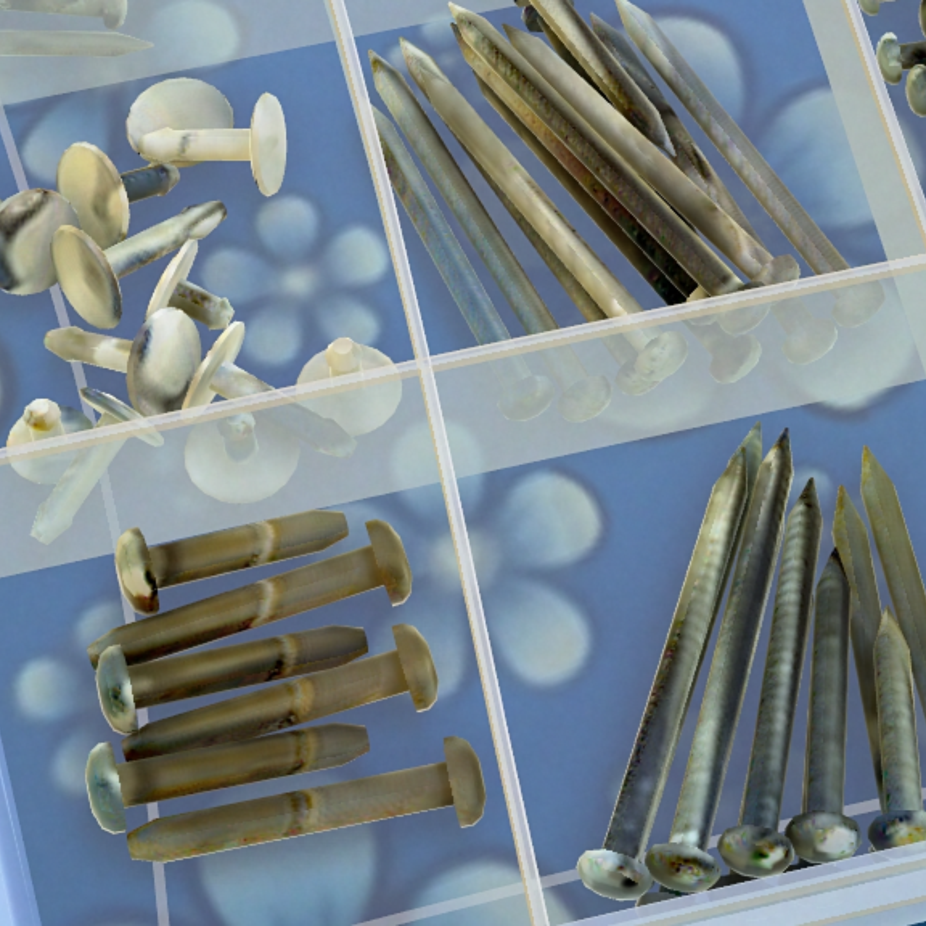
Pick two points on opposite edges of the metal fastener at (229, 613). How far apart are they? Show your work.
Actual span ≈ 3.8 cm
Edge pixels: (90, 660), (406, 555)
Span in pixels = √((406 − 90)² + (660 − 555)²) = 333 px
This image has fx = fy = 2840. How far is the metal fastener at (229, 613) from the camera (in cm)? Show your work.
Distance = focal length × actual span ÷ span in pixels = 2840 × 3.8 ÷ 333 = 32.4 cm
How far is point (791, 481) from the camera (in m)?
0.330
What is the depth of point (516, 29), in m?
0.363
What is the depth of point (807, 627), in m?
0.324
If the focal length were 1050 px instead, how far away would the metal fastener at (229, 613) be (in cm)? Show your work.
Distance = focal length × actual span ÷ span in pixels = 1050 × 3.8 ÷ 333 = 12.0 cm
